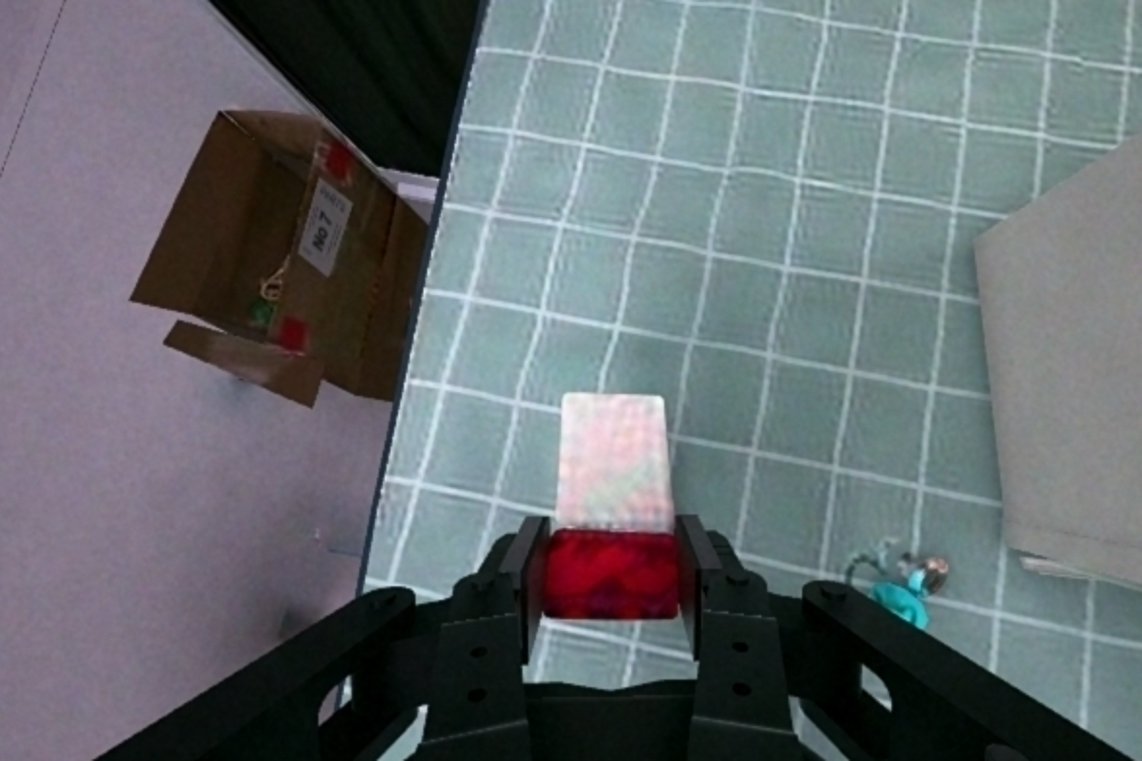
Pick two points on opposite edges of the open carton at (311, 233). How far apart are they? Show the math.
Physical size ≈ 38.1 cm
Edge pixels: (248, 380), (349, 147)
Size in pixels = sqrt((349 - 248)^2 + (380 - 147)^2) = 254 px
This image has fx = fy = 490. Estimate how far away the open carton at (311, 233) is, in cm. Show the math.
Distance from the camera = focal length * physical size / size in pixels = 490 * 38.1 / 254 = 73.5 cm
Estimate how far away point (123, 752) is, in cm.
6.1
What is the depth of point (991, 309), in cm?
23.2
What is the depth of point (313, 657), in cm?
7.9
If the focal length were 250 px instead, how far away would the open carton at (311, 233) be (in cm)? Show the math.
Distance from the camera = focal length * physical size / size in pixels = 250 * 38.1 / 254 = 37.5 cm
